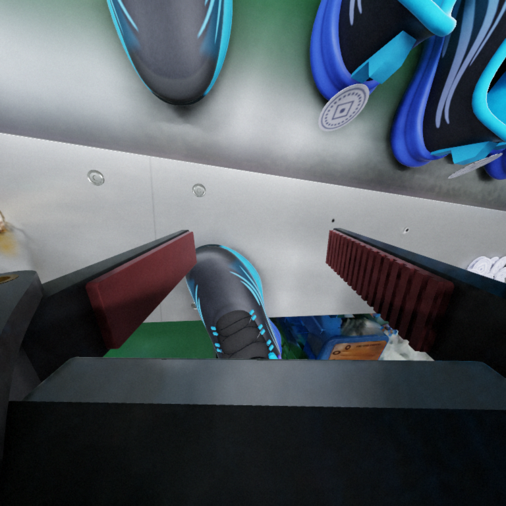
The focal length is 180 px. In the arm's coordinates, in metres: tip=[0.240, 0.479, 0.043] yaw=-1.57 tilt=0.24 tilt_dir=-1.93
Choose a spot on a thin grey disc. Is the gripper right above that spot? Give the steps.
Thin grey disc: at (470, 167)
Spot straight below the gripper: (237, 211)
Error right in the picture ~ 0.333 m
Error up in the picture ~ 0.050 m
Picture right, in the arm's axes = (cos(yaw), sin(yaw)) = (cos(-1.57), sin(-1.57)) = (0.001, -1.000)
Picture up, in the arm's axes = (-sin(yaw), cos(yaw)) = (1.000, 0.001)
Move = error right * picture right + error up * picture up = 0.333 * (0.001, -1.000) + 0.050 * (1.000, 0.001) = (0.050, -0.333) m
Goal = tip + move = (0.240, 0.479) + (0.050, -0.333) = (0.290, 0.146) m
Distance to move = sqrt(0.050**2 + (-0.333)**2) = 0.337 m
Lined up (within 0.02 m)? 0.337 >= 0.02, so no
